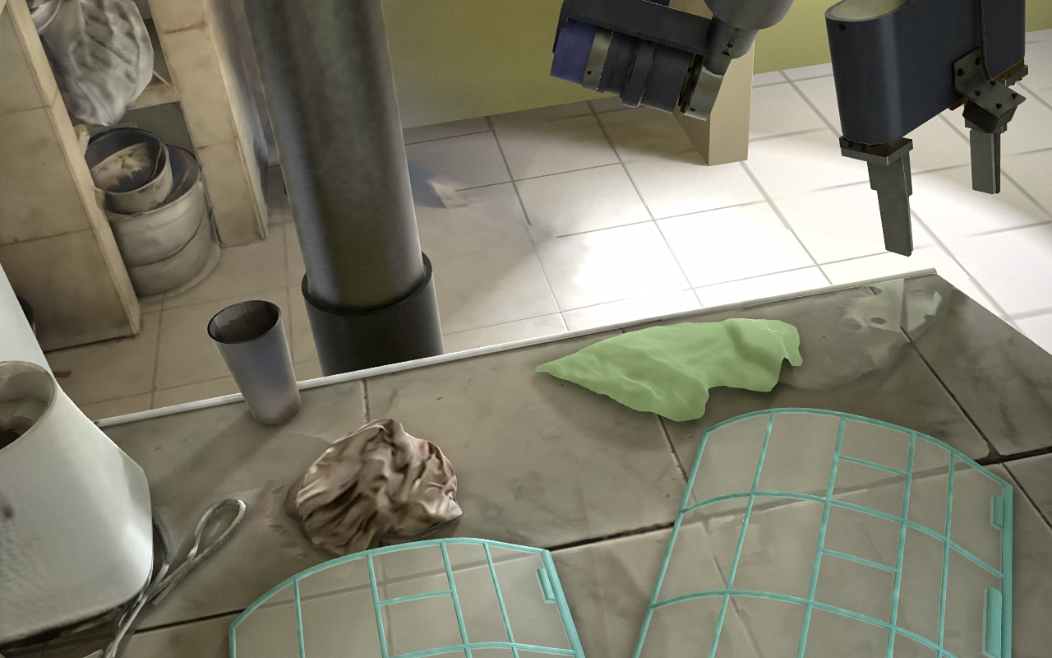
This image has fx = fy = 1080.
The real-world width of the crumpled rag @ x=336, y=504 is close to 0.136 meters.
Side to side, the width of the metallic cup @ x=256, y=345 is about 0.057 meters.
The span of the metallic cup @ x=256, y=345 along its longest direction is 0.116 meters.
The metallic cup @ x=256, y=345 lies at roughly 0.950 meters from the camera.
The estimated distance from the metallic cup @ x=256, y=345 to the green cloth @ x=759, y=347 is 0.460 meters.
